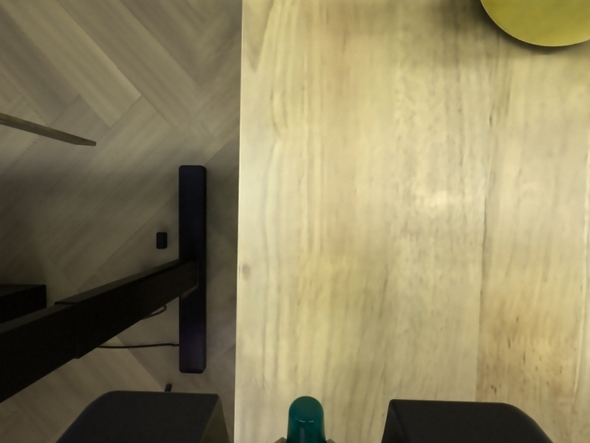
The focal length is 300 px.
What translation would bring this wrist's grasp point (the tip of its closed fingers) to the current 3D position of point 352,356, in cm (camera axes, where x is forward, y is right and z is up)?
(3.9, 2.9, 2.3)

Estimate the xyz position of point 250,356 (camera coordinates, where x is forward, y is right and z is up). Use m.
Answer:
(0.178, -0.026, -0.080)

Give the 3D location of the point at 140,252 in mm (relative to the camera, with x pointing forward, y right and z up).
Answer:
(911, -468, -94)

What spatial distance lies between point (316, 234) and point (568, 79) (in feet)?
0.515

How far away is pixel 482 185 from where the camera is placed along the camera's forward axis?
16.5 centimetres

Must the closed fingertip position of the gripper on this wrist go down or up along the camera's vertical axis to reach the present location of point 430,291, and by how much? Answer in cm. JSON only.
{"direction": "up", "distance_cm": 6.2}

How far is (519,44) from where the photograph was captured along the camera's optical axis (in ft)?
0.528

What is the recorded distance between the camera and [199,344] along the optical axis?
0.870 metres

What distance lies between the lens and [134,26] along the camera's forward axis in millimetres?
890

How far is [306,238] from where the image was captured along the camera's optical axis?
6.82 inches

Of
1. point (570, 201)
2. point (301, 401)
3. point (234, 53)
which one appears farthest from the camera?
point (234, 53)

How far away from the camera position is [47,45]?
0.914 metres

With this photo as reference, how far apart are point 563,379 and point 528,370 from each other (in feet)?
0.061

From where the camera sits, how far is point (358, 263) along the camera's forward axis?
17.1 cm

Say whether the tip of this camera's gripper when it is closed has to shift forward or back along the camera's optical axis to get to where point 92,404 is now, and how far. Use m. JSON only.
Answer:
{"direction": "back", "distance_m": 0.089}

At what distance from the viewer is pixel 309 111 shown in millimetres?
171

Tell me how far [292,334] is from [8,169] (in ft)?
3.921

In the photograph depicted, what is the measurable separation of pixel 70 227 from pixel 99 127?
12.65 inches

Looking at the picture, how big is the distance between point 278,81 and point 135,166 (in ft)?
2.870

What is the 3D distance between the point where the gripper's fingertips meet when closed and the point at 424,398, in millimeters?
79

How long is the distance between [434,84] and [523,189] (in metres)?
0.075

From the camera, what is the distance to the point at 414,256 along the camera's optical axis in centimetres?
16.9

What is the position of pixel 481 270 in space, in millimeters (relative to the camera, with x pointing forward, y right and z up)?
(166, 104, -27)

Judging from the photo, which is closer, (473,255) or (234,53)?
(473,255)

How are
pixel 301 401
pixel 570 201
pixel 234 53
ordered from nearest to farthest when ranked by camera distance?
1. pixel 301 401
2. pixel 570 201
3. pixel 234 53
